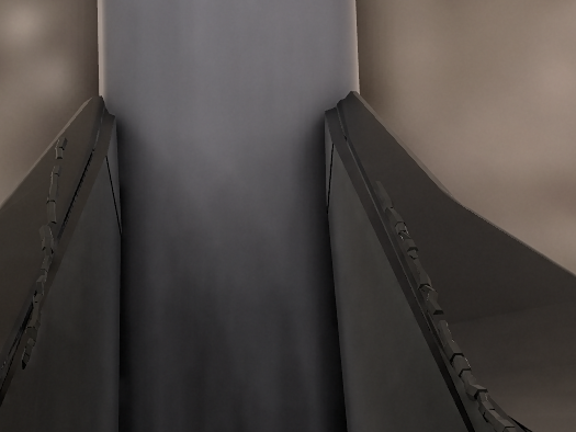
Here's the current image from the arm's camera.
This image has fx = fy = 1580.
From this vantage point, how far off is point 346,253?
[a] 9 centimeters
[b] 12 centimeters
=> b
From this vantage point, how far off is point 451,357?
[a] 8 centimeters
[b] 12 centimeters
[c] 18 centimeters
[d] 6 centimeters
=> a
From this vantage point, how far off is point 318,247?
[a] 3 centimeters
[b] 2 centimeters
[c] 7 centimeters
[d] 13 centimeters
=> d
